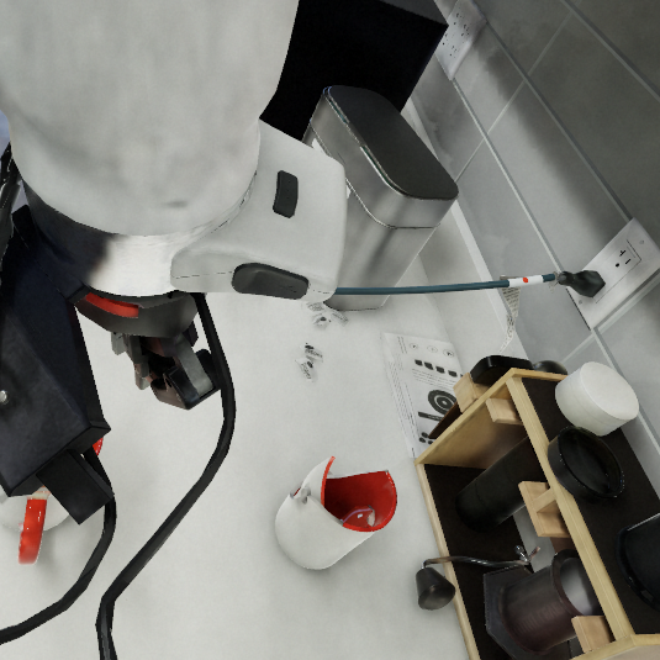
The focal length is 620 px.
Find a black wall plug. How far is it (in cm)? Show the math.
Location: (589, 286)
Endpoints: (549, 283), (605, 283)
Apparent span = 605 - 549 = 56 px
True span ≈ 6.1 cm
Distance from the camera = focal length * true span / apparent span = 620 * 6.1 / 56 = 67.5 cm
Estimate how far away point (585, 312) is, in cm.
72.0
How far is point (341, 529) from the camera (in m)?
0.55
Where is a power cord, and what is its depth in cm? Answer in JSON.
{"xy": [507, 288], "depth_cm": 71.8}
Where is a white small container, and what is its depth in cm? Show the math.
Location: (591, 406)
Endpoints: (576, 371), (616, 427)
Apparent span = sqrt((616 - 576)^2 + (427 - 371)^2) = 69 px
True span ≈ 6.4 cm
Distance from the camera = focal length * true span / apparent span = 620 * 6.4 / 69 = 57.5 cm
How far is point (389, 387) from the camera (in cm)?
82.8
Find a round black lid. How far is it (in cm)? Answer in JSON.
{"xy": [576, 465], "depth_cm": 56.4}
